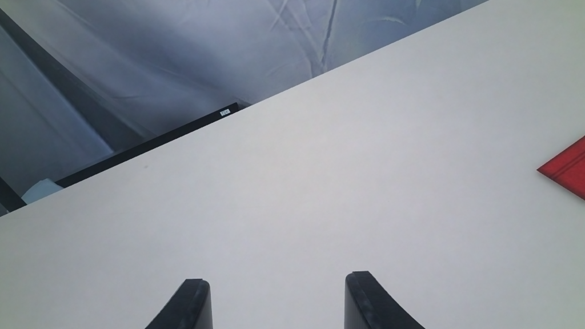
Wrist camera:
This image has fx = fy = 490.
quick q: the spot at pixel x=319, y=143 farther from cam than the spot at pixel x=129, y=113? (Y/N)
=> N
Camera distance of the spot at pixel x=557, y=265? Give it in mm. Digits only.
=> 382
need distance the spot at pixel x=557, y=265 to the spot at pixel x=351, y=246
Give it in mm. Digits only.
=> 172
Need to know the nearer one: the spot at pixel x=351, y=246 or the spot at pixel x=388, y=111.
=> spot at pixel x=351, y=246
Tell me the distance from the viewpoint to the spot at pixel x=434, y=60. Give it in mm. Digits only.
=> 615
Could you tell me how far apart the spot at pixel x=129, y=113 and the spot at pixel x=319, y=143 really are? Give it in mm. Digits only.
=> 545
